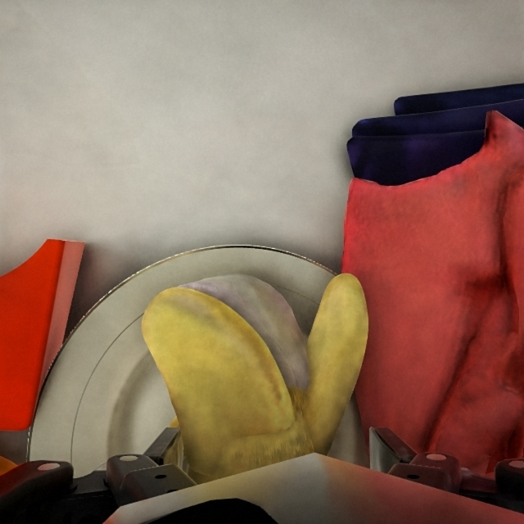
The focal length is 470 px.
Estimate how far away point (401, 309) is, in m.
0.189
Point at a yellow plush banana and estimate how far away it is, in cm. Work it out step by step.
Pixel: (241, 403)
Edge pixels: (167, 388), (365, 345)
Span in pixels = sqrt((365 - 167)^2 + (388 - 345)^2) = 203 px
Actual span: about 6.5 cm
Depth = focal length * actual span / span in pixels = 470 * 6.5 / 203 = 15.0 cm
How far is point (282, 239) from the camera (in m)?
0.211
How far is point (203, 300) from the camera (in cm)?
14.6
